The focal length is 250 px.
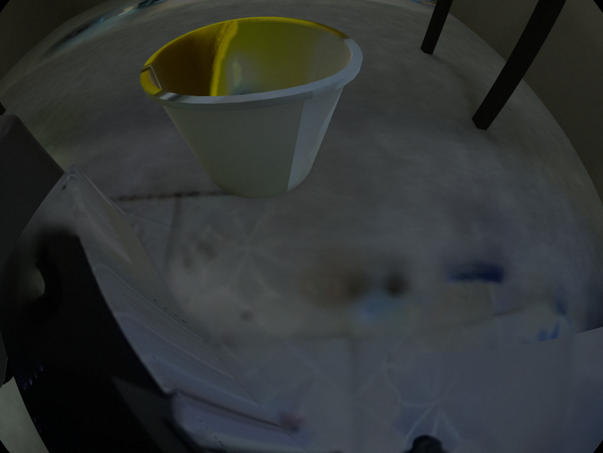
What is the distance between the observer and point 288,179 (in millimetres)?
393

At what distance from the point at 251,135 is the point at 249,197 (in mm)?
176

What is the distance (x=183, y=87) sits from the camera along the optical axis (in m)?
0.347

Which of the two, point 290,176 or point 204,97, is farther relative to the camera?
point 290,176

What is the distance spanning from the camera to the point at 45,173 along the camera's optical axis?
284mm

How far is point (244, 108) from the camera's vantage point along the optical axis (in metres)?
0.205

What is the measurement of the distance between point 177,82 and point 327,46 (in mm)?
242

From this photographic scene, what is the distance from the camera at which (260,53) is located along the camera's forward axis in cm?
38.6

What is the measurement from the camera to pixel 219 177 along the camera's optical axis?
1.233 ft

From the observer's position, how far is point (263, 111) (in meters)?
0.225

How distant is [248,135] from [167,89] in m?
0.181

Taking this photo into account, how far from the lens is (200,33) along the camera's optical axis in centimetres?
31.1

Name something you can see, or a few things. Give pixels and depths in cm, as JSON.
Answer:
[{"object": "bucket", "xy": [265, 84], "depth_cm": 44.5}]

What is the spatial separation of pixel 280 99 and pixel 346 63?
0.152 metres

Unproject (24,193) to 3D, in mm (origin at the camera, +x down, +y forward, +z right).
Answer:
(-56, 245, -473)

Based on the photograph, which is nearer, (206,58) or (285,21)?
(285,21)

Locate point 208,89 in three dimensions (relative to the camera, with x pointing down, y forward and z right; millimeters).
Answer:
(-253, 404, -173)
